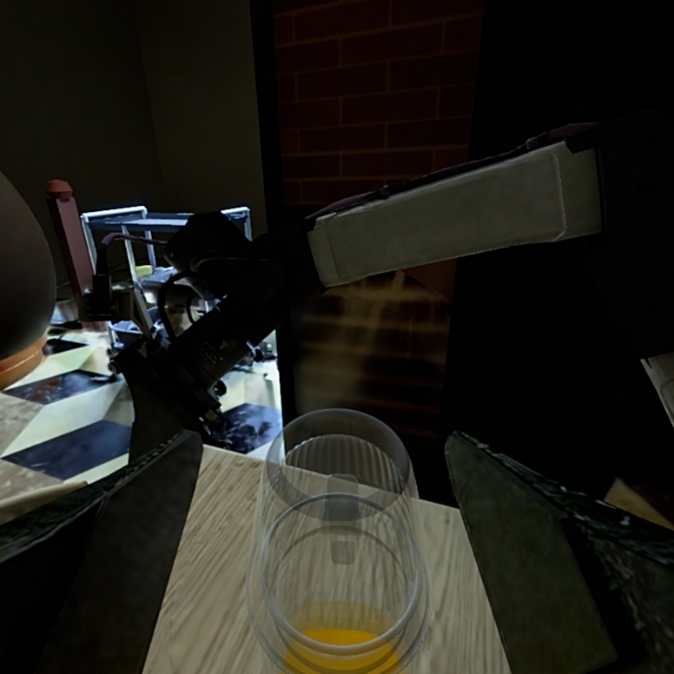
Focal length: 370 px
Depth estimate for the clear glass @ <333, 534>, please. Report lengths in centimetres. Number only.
12.8

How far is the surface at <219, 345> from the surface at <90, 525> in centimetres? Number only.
26.3

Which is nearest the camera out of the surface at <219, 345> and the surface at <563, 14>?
surface at <219, 345>

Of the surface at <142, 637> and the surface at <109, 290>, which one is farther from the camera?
surface at <109, 290>

